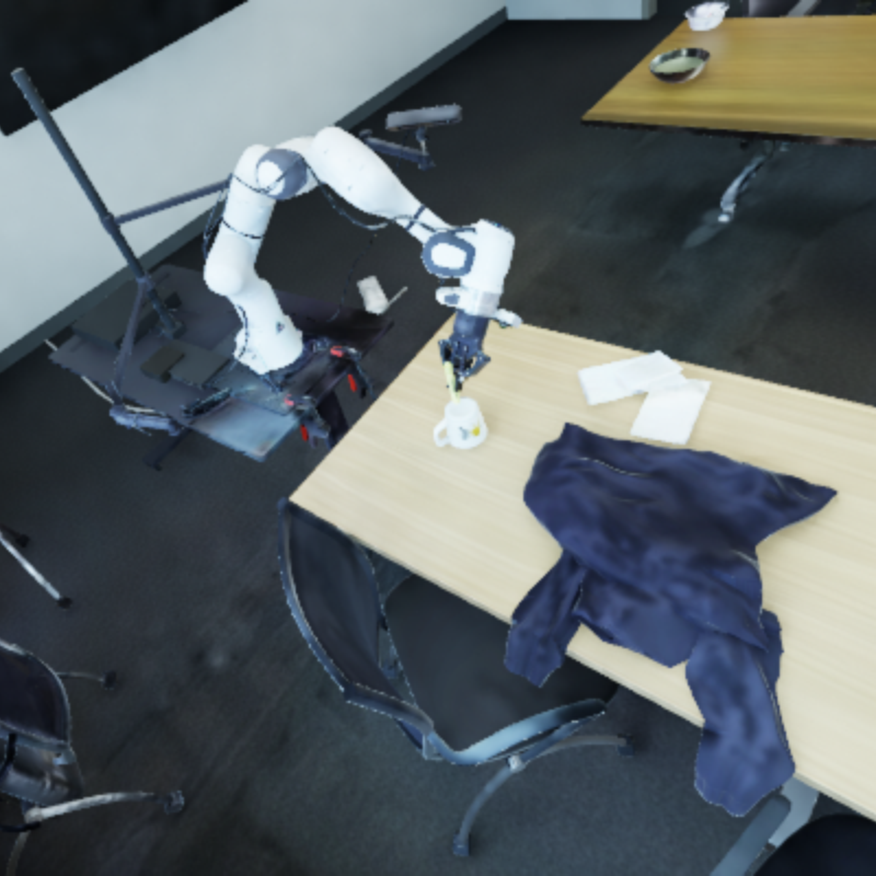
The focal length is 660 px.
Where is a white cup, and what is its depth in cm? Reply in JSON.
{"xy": [474, 428], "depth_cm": 150.7}
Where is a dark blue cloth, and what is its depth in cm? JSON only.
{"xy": [623, 566], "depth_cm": 118.0}
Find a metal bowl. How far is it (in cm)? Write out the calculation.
Location: (664, 68)
Edges: (648, 65), (704, 65)
Size in pixels = 704 - 648 = 56 px
True size: about 20.4 cm
Depth = focal length * true size / size in pixels = 660 * 20.4 / 56 = 240.4 cm
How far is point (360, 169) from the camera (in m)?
1.34
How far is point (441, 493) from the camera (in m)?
1.48
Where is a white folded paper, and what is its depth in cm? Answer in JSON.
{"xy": [609, 388], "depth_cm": 153.1}
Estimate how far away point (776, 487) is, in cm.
122.1
